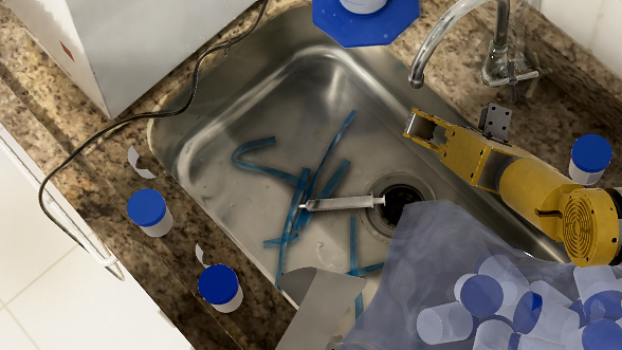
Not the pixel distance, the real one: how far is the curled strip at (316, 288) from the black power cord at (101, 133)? It's about 35 centimeters.
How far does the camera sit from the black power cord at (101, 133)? Depth: 123 centimeters.
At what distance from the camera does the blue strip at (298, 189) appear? 136 centimeters from the camera.
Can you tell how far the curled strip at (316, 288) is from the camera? The depth is 111 centimeters.
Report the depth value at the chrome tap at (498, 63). Approximately 118 centimeters.
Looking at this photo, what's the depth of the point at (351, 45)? Somewhere near 126 centimeters.
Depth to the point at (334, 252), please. Maybe 133 centimeters.
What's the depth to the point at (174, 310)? Around 113 centimeters.
